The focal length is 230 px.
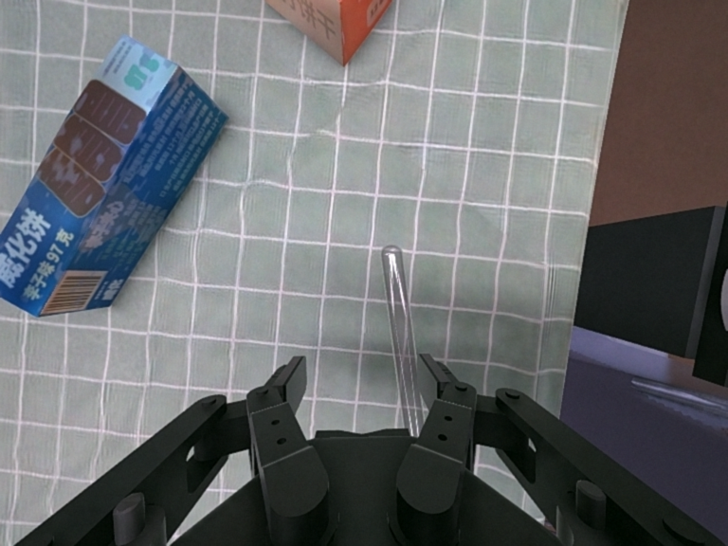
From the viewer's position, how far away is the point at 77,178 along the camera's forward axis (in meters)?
0.157

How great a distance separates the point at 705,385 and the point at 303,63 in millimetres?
619

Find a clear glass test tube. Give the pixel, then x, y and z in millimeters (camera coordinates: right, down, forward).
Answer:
(410, 397), at (39, 103, 191)

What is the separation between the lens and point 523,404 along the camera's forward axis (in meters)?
0.087

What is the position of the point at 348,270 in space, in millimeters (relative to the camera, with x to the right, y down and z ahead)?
(-14, -2, 209)

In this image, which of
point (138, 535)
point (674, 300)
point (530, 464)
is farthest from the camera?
point (674, 300)

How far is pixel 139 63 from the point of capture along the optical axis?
6.02 inches

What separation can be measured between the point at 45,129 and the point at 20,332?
7.20 inches

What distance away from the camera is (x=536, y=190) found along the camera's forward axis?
20.5 cm

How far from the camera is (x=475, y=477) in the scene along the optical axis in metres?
0.060

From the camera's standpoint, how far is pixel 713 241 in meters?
0.208

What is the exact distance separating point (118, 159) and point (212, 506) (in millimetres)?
300

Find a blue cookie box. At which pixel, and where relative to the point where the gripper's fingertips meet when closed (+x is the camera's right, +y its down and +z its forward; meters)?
[93, 246], offset (-0.195, -0.079, 0.025)

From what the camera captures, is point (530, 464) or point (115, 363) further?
point (115, 363)

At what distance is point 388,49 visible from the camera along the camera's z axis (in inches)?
7.89

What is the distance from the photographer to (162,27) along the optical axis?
20.1 cm

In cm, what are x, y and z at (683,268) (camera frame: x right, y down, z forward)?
(30.6, -0.4, 22.1)

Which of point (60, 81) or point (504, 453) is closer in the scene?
point (504, 453)

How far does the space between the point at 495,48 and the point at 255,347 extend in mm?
337
